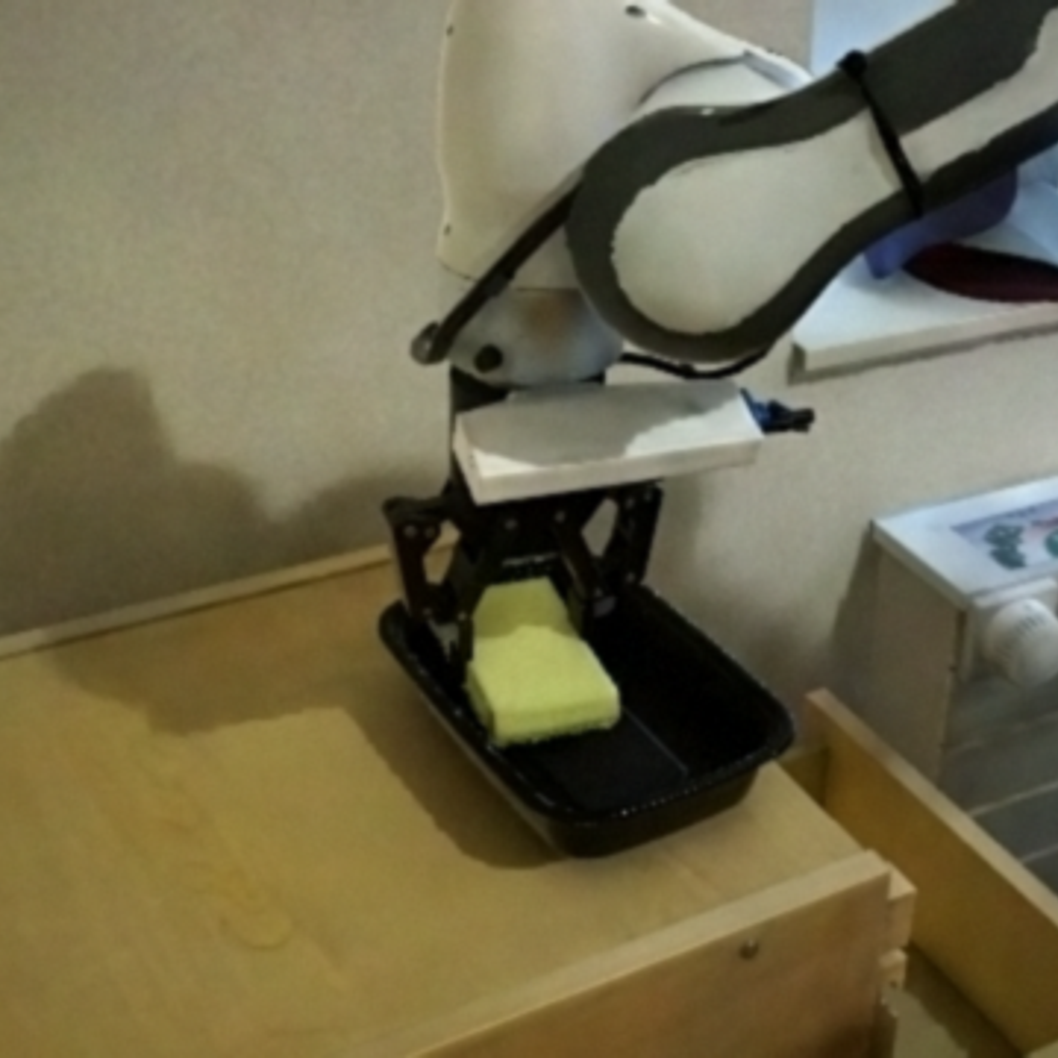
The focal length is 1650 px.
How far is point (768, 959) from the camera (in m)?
0.765
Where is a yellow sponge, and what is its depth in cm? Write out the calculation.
Pixel: (553, 674)
Edges: (468, 696), (579, 640)
Size in pixels = √((579 - 468)² + (696 - 640)²) = 124 px
Physical size ≈ 6.7 cm
Distance = focal length · physical size / size in pixels = 1650 · 6.7 / 124 = 89.2 cm
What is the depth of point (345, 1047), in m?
0.684
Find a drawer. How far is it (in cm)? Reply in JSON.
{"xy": [883, 1018], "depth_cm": 84.0}
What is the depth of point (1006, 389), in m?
1.345
